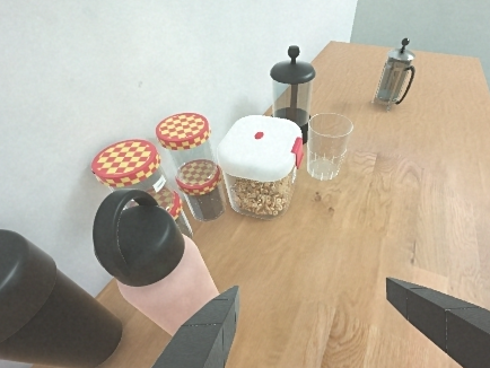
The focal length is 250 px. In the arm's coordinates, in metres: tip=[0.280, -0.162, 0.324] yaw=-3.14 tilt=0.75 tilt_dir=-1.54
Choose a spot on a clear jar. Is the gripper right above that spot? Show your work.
Clear jar: at (187, 171)
Where the gripper would land: (293, 366)
Error right in the picture: about -0.145 m
Error up in the picture: about 0.241 m
Picture right, in the arm's axes = (cos(yaw), sin(yaw)) = (cos(-3.14), sin(-3.14)) = (-1.000, -0.002)
Picture up, in the arm's axes = (-sin(yaw), cos(yaw)) = (0.002, -1.000)
Move = error right * picture right + error up * picture up = -0.145 * (-1.000, -0.002) + 0.241 * (0.002, -1.000) = (0.145, -0.241) m
Target = tip + move = (0.280, -0.162) + (0.145, -0.241) = (0.425, -0.403) m
Distance to move = sqrt(0.145^2 + (-0.241)^2) = 0.281 m
Lined up (within 0.02 m)? 0.281 >= 0.02, so no
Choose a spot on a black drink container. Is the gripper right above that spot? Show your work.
Black drink container: at (75, 335)
Where the gripper would land: (293, 366)
Error right in the picture: about -0.238 m
Error up in the picture: about 0.029 m
Picture right, in the arm's axes = (cos(yaw), sin(yaw)) = (cos(-3.14), sin(-3.14)) = (-1.000, -0.002)
Picture up, in the arm's axes = (-sin(yaw), cos(yaw)) = (0.002, -1.000)
Move = error right * picture right + error up * picture up = -0.238 * (-1.000, -0.002) + 0.029 * (0.002, -1.000) = (0.238, -0.029) m
Target = tip + move = (0.280, -0.162) + (0.238, -0.029) = (0.518, -0.191) m
Distance to move = sqrt(0.238^2 + (-0.029)^2) = 0.240 m
Lined up (within 0.02 m)? 0.240 >= 0.02, so no
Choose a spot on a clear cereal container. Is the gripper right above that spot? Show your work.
Clear cereal container: at (251, 163)
Where the gripper would land: (293, 366)
Error right in the picture: about -0.047 m
Error up in the picture: about 0.247 m
Picture right, in the arm's axes = (cos(yaw), sin(yaw)) = (cos(-3.14), sin(-3.14)) = (-1.000, -0.002)
Picture up, in the arm's axes = (-sin(yaw), cos(yaw)) = (0.002, -1.000)
Move = error right * picture right + error up * picture up = -0.047 * (-1.000, -0.002) + 0.247 * (0.002, -1.000) = (0.047, -0.247) m
Target = tip + move = (0.280, -0.162) + (0.047, -0.247) = (0.327, -0.409) m
Distance to move = sqrt(0.047^2 + (-0.247)^2) = 0.251 m
Lined up (within 0.02 m)? 0.251 >= 0.02, so no
